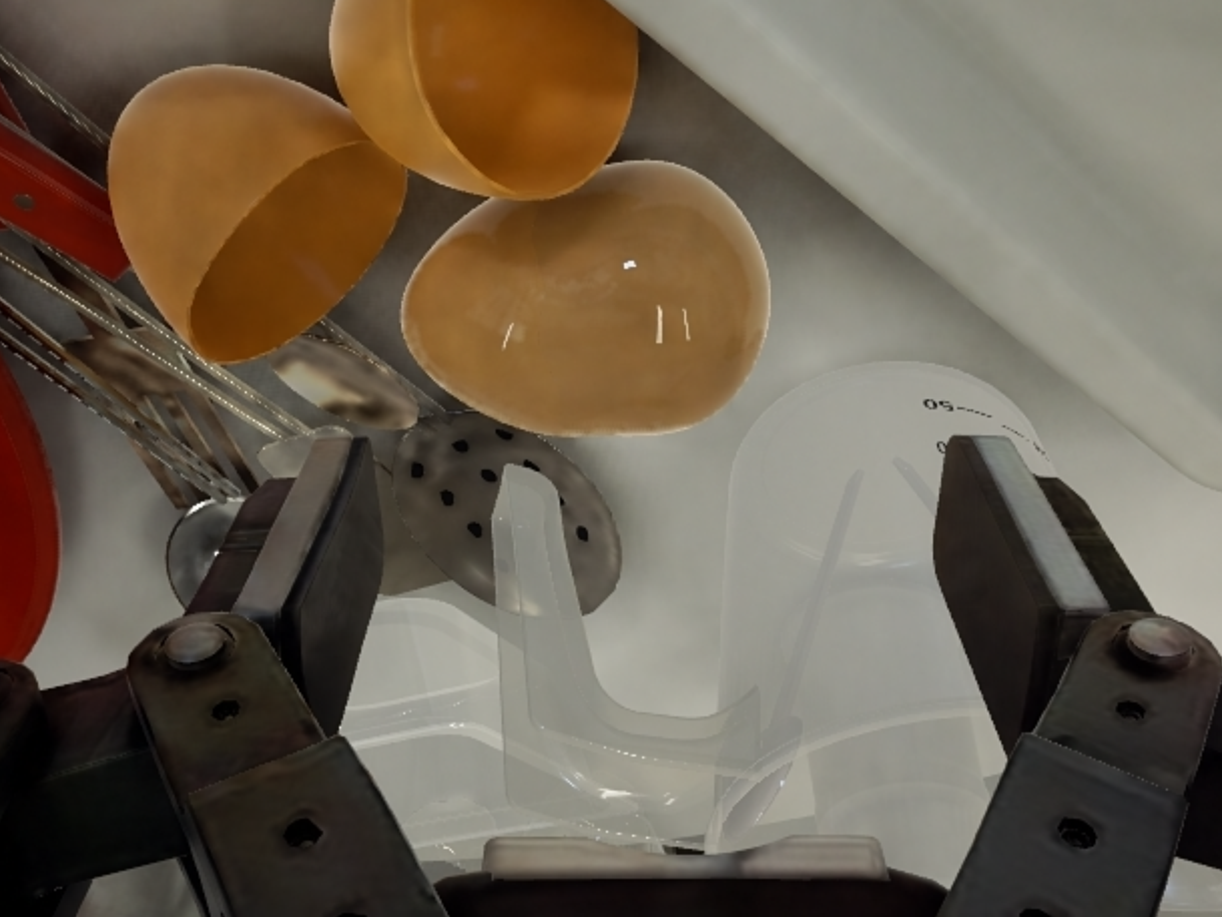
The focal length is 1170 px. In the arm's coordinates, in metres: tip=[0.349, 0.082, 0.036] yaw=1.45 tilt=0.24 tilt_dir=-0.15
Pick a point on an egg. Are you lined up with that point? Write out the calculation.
Egg: at (594, 336)
Going straight down, the gripper lands at: (656, 357)
Error right in the picture ≈ -0.009 m
Error up in the picture ≈ 0.003 m
Picture right, in the arm's axes = (cos(yaw), sin(yaw)) = (cos(1.45), sin(1.45)) = (0.121, 0.993)
Picture up, in the arm's axes = (-sin(yaw), cos(yaw)) = (-0.993, 0.121)
Move = error right · picture right + error up · picture up = -0.009 · (0.121, 0.993) + 0.003 · (-0.993, 0.121) = (-0.004, -0.009) m
Goal = tip + move = (0.349, 0.082) + (-0.004, -0.009) = (0.345, 0.073) m
Length of the move = √((-0.004)² + (-0.009)²) = 0.010 m
Lined up (within 0.02 m)? 0.010 < 0.02, so yes
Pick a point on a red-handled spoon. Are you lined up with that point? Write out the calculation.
Red-handled spoon: at (81, 223)
Going straight down, the gripper lands at: (656, 357)
Error right in the picture ≈ -0.095 m
Error up in the picture ≈ 0.006 m
Picture right, in the arm's axes = (cos(yaw), sin(yaw)) = (cos(1.45), sin(1.45)) = (0.121, 0.993)
Picture up, in the arm's axes = (-sin(yaw), cos(yaw)) = (-0.993, 0.121)
Move = error right · picture right + error up · picture up = -0.095 · (0.121, 0.993) + 0.006 · (-0.993, 0.121) = (-0.017, -0.094) m
Goal = tip + move = (0.349, 0.082) + (-0.017, -0.094) = (0.332, -0.012) m
Length of the move = √((-0.017)² + (-0.094)²) = 0.096 m
Lined up (within 0.02 m)? 0.096 ≥ 0.02, so no
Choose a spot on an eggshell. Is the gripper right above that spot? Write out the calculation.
Eggshell: at (257, 173)
Going straight down, the gripper lands at: (656, 357)
Error right in the picture ≈ -0.057 m
Error up in the picture ≈ 0.027 m
Picture right, in the arm's axes = (cos(yaw), sin(yaw)) = (cos(1.45), sin(1.45)) = (0.121, 0.993)
Picture up, in the arm's axes = (-sin(yaw), cos(yaw)) = (-0.993, 0.121)
Move = error right · picture right + error up · picture up = -0.057 · (0.121, 0.993) + 0.027 · (-0.993, 0.121) = (-0.034, -0.053) m
Goal = tip + move = (0.349, 0.082) + (-0.034, -0.053) = (0.315, 0.029) m
Length of the move = √((-0.034)² + (-0.053)²) = 0.063 m
Lined up (within 0.02 m)? 0.063 ≥ 0.02, so no
